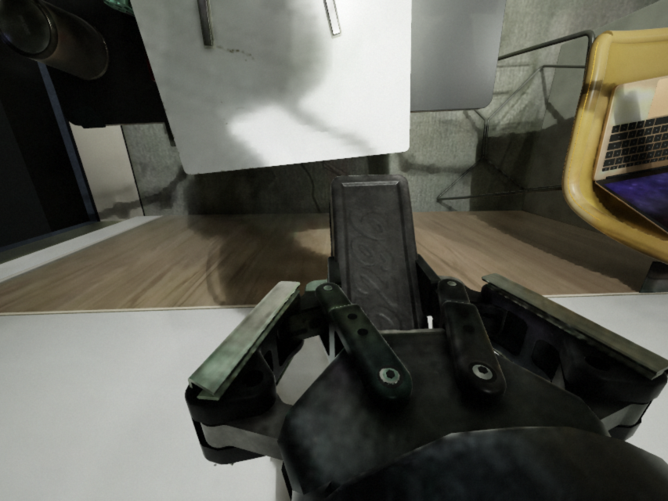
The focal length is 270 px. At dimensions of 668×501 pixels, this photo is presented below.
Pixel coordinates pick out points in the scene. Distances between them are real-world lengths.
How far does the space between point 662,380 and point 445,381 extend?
2.36 inches

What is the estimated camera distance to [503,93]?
4.041 ft

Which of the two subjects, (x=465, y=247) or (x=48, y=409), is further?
(x=465, y=247)

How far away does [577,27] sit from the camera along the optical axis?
1.154m

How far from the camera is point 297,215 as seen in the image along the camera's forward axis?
52.75 inches

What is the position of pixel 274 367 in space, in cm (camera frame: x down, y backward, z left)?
(4.5, -10.3, 2.3)

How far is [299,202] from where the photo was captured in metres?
1.367

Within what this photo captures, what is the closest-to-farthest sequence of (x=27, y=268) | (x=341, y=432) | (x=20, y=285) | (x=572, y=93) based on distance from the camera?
1. (x=341, y=432)
2. (x=20, y=285)
3. (x=27, y=268)
4. (x=572, y=93)

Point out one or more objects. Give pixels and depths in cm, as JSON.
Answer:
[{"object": "yellow chair", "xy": [606, 62], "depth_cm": 54.1}, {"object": "metallic cup", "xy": [68, 31], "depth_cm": 29.4}, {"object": "open laptop", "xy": [654, 120], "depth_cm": 59.1}]

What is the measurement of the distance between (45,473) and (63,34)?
1.482 feet

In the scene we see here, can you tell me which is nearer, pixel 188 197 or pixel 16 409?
pixel 16 409

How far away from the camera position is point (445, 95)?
38.2 cm

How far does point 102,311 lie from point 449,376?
0.681 m

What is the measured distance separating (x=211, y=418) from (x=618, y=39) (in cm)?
91.2

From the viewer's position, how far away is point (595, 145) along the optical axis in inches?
24.38

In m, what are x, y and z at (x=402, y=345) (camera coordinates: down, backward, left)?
(0.033, -0.091, -0.024)

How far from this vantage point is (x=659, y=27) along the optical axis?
82.5cm

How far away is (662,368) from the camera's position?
0.236ft
